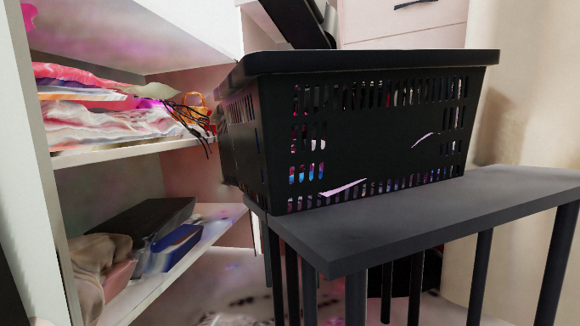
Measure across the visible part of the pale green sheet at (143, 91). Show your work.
Physical size ≈ 13.4 cm
Edges: (122, 91), (179, 91)
Size in pixels = 179 - 122 = 57 px
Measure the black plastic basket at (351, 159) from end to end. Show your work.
Physical size ≈ 43.6 cm
Edges: (228, 134), (472, 131)
Size in pixels = sqrt((472 - 228)^2 + (134 - 131)^2) = 244 px
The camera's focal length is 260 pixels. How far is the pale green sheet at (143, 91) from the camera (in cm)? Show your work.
Distance from the camera = focal length * physical size / size in pixels = 260 * 13.4 / 57 = 61.1 cm
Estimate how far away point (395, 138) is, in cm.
40.0
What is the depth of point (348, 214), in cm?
34.9
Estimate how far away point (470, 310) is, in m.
0.572
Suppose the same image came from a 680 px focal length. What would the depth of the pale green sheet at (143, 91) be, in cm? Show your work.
Distance from the camera = focal length * physical size / size in pixels = 680 * 13.4 / 57 = 159.9 cm
